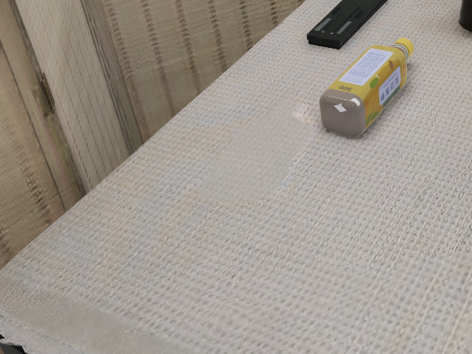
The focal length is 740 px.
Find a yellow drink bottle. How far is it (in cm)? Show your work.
Pixel: (386, 69)
Opposite edges: (346, 69), (385, 107)
Apparent size = √((385 - 346)² + (107 - 69)²) = 54 px
Physical size ≈ 7.5 cm
Distance = focal length × physical size / apparent size = 740 × 7.5 / 54 = 102.8 cm
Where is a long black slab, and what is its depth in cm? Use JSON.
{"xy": [335, 35], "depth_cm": 118.4}
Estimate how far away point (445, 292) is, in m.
0.764
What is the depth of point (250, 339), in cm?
73.4
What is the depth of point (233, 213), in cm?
88.7
